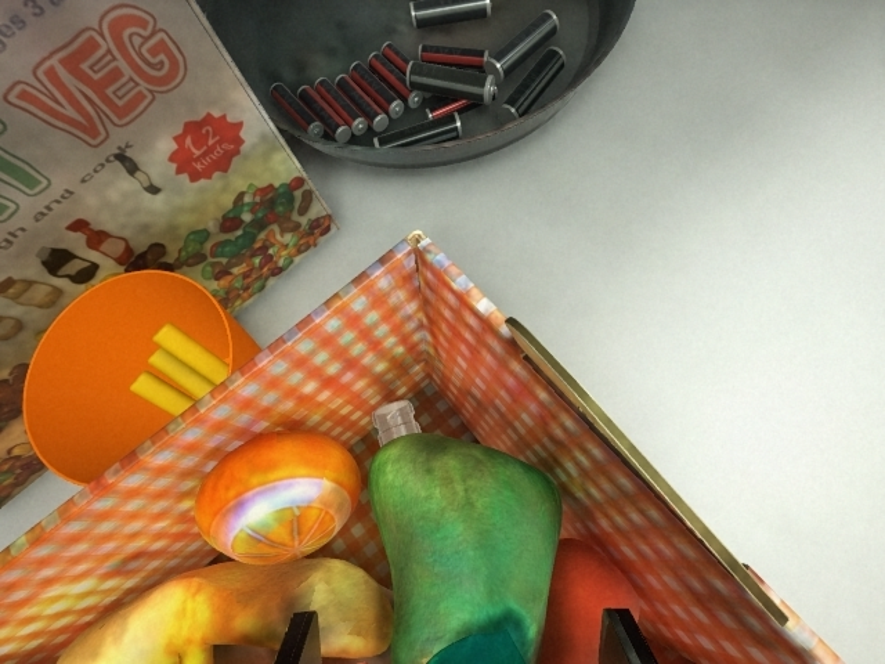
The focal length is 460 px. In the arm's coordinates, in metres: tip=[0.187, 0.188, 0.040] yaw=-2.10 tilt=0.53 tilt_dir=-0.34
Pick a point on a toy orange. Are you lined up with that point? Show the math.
Toy orange: pixel (303, 511)
Where the gripper would land: (467, 578)
Error right in the picture ≈ -0.049 m
Error up in the picture ≈ 0.027 m
Picture right, in the arm's axes = (cos(yaw), sin(yaw)) = (cos(-2.10), sin(-2.10)) = (-0.505, -0.863)
Picture up, in the arm's axes = (-sin(yaw), cos(yaw)) = (0.863, -0.505)
Move = error right · picture right + error up · picture up = -0.049 · (-0.505, -0.863) + 0.027 · (0.863, -0.505) = (0.048, 0.029) m
Target = tip + move = (0.187, 0.188) + (0.048, 0.029) = (0.235, 0.217) m
Length of the move = √(0.048² + 0.029²) = 0.056 m
Lined up (within 0.02 m)? 0.056 ≥ 0.02, so no
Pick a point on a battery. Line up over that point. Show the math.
Battery: pixel (422, 78)
Where the gripper would land: (467, 578)
Error right in the picture ≈ -0.021 m
Error up in the picture ≈ 0.247 m
Picture right, in the arm's axes = (cos(yaw), sin(yaw)) = (cos(-2.10), sin(-2.10)) = (-0.505, -0.863)
Picture up, in the arm's axes = (-sin(yaw), cos(yaw)) = (0.863, -0.505)
Move = error right · picture right + error up · picture up = -0.021 · (-0.505, -0.863) + 0.247 · (0.863, -0.505) = (0.224, -0.107) m
Target = tip + move = (0.187, 0.188) + (0.224, -0.107) = (0.411, 0.081) m
Length of the move = √(0.224² + (-0.107)²) = 0.248 m
Lined up already (within 0.02 m)? 0.248 ≥ 0.02, so no
